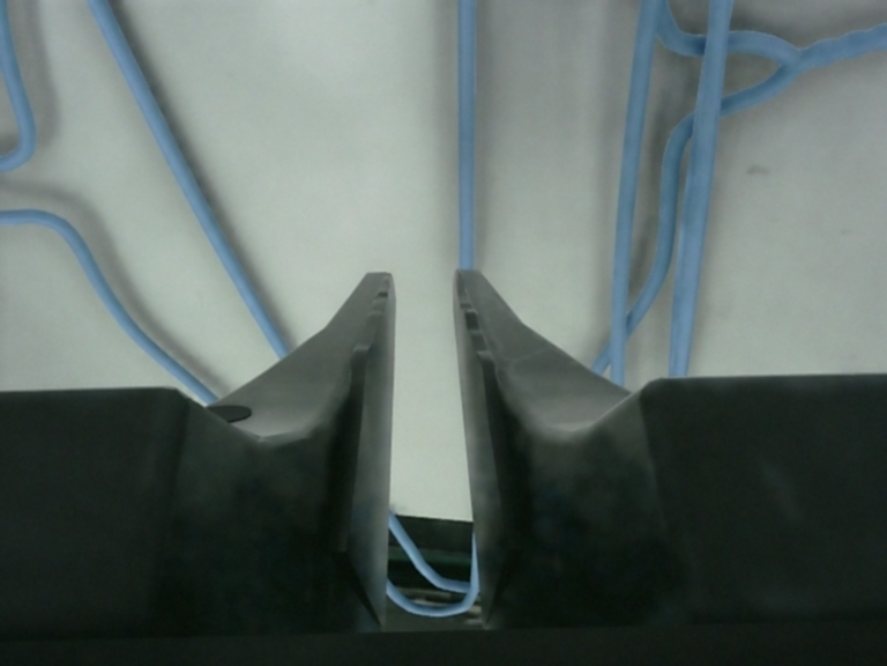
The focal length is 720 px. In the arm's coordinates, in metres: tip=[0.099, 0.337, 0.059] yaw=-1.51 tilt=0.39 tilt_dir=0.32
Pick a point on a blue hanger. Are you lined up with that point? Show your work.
Blue hanger: pixel (468, 115)
Where the gripper would land: (448, 150)
Error right in the picture ≈ 0.006 m
Error up in the picture ≈ 0.015 m
Picture right, in the arm's axes = (cos(yaw), sin(yaw)) = (cos(-1.51), sin(-1.51)) = (0.061, -0.998)
Picture up, in the arm's axes = (-sin(yaw), cos(yaw)) = (0.998, 0.061)
Move = error right × picture right + error up × picture up = 0.006 × (0.061, -0.998) + 0.015 × (0.998, 0.061) = (0.015, -0.005) m
Target = tip + move = (0.099, 0.337) + (0.015, -0.005) = (0.114, 0.332) m
Distance to move = √(0.015² + (-0.005)²) = 0.016 m
Lined up (within 0.02 m)? 0.016 < 0.02, so yes
